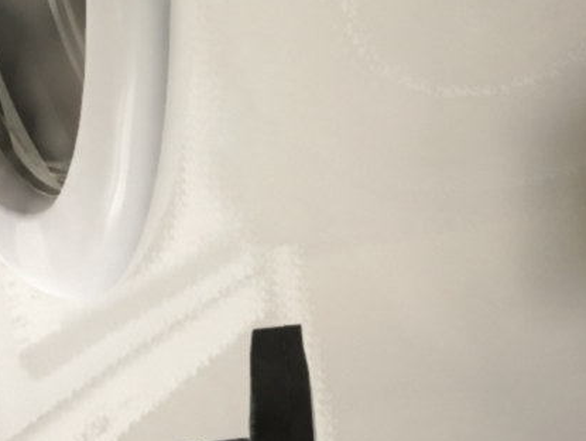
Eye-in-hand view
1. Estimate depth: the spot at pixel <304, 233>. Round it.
I'd estimate 22 cm.
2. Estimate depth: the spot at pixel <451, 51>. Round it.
I'd estimate 17 cm.
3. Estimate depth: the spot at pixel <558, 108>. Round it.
I'd estimate 15 cm.
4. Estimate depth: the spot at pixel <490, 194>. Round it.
I'd estimate 17 cm.
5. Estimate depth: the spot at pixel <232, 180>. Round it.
I'd estimate 25 cm.
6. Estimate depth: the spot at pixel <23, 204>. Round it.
I'd estimate 43 cm.
